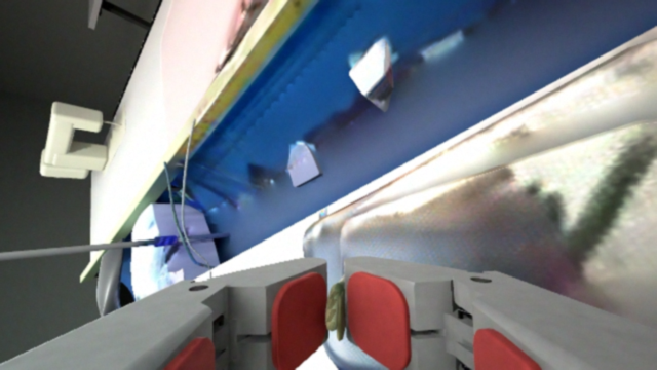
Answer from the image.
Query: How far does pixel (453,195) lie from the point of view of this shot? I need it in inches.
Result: ~7.6 in
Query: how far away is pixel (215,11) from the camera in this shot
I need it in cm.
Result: ~49.9 cm
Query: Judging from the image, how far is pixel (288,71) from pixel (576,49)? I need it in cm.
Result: ~47.0 cm
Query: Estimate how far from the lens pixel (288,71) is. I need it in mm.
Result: ~508 mm
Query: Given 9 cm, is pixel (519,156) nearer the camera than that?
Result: No
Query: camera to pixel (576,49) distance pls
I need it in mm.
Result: ~347 mm
